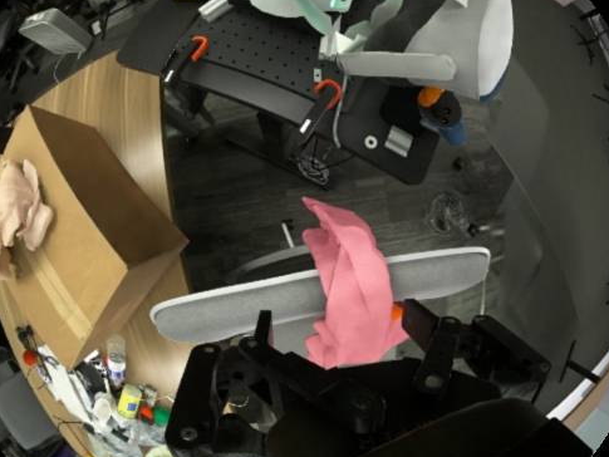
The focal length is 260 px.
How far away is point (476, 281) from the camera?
27.9cm

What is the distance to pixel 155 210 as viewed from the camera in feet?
1.716

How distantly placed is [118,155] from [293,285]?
0.607 m

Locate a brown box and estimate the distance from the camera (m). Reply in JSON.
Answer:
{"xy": [82, 308], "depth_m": 0.306}

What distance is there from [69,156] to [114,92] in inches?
12.30

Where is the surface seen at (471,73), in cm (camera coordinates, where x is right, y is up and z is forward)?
(13.9, 12.8, 15.2)

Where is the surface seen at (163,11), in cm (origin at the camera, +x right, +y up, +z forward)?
(-26.4, 41.4, 30.8)

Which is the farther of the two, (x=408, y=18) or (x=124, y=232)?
(x=124, y=232)

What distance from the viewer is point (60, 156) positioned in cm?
30.2

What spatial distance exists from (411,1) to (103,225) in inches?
27.45

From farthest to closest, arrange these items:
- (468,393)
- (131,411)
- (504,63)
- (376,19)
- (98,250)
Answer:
(131,411), (98,250), (376,19), (504,63), (468,393)

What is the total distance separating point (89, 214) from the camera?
11.74 inches

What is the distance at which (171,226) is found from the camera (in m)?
0.535

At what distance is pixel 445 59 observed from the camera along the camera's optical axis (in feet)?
0.515

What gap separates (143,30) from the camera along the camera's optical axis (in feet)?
1.015

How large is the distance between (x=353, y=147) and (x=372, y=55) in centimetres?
16.1

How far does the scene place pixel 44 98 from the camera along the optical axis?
0.474 m

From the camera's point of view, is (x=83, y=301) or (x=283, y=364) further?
(x=83, y=301)
